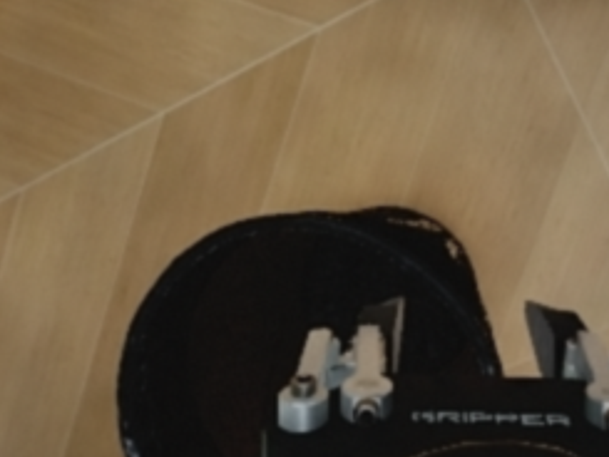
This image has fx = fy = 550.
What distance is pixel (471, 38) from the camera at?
~50.9 cm
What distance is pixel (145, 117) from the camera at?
~65.3 cm
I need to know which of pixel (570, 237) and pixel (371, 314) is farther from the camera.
pixel (570, 237)
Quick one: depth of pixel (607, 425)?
~10.3 cm
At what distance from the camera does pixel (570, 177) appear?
~49.6 cm
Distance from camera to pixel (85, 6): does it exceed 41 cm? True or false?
true
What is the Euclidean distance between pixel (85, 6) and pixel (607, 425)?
~69.1 cm
